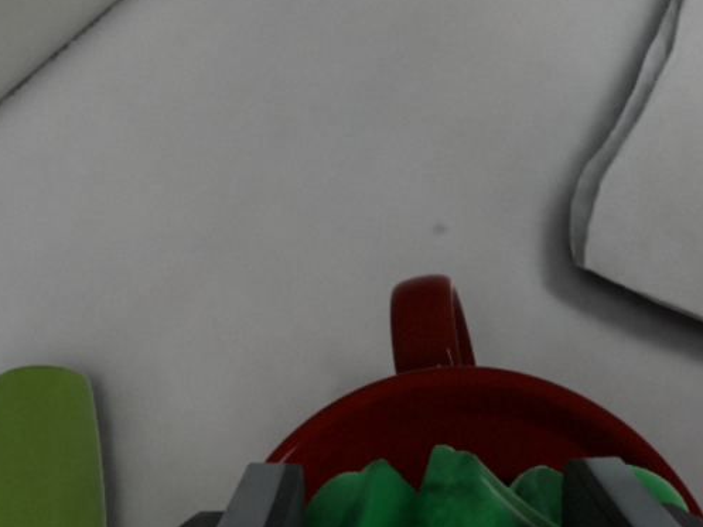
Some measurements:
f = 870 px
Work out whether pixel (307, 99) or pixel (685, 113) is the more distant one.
pixel (307, 99)
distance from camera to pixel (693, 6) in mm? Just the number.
250
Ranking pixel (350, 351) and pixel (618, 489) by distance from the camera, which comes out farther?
pixel (350, 351)
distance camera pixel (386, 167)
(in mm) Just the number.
281
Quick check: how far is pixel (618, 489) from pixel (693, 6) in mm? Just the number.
201
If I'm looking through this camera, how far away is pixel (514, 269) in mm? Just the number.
255
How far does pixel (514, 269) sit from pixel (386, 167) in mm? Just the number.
55
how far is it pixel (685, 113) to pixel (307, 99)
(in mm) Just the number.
126
